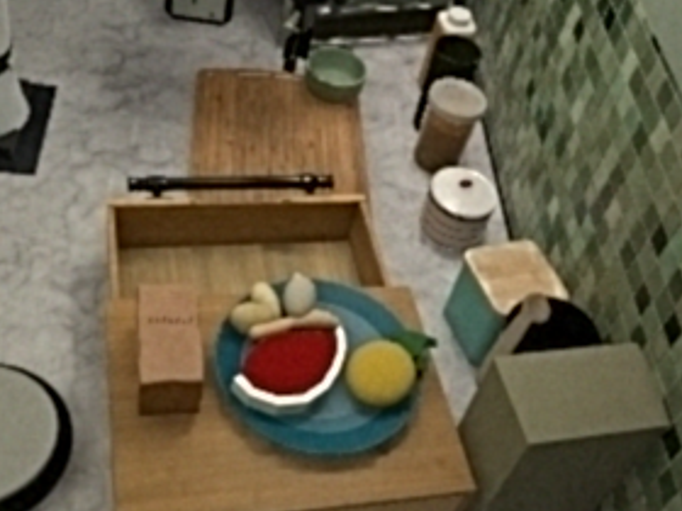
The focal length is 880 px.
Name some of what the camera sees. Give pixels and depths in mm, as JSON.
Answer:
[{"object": "small brown box", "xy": [161, 363], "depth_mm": 969}, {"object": "grey box", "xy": [549, 463], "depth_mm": 969}, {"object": "green dish", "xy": [344, 76], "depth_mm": 1673}, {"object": "wooden box", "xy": [249, 483], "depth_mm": 975}]

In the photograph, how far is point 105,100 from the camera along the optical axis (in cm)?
153.2

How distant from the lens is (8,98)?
136.9 centimetres

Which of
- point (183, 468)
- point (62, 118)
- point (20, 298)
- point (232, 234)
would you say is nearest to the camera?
point (183, 468)

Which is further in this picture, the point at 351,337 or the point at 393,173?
the point at 393,173

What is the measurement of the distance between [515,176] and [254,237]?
0.466 meters

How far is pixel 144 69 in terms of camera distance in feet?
5.276

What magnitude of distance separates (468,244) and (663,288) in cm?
46.5

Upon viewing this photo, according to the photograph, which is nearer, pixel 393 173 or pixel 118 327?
pixel 118 327

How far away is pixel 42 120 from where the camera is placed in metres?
1.461

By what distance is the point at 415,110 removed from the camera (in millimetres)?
1678

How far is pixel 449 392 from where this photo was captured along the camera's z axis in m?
1.262

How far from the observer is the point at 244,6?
1799 millimetres

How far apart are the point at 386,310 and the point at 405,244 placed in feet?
1.010

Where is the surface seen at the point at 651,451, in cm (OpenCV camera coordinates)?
(35.0, 22.1, 99.9)

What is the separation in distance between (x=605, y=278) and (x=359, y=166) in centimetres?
52.3

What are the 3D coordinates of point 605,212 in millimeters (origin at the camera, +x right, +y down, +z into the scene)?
(347, -56, 1163)

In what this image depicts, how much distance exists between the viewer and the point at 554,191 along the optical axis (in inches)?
52.48
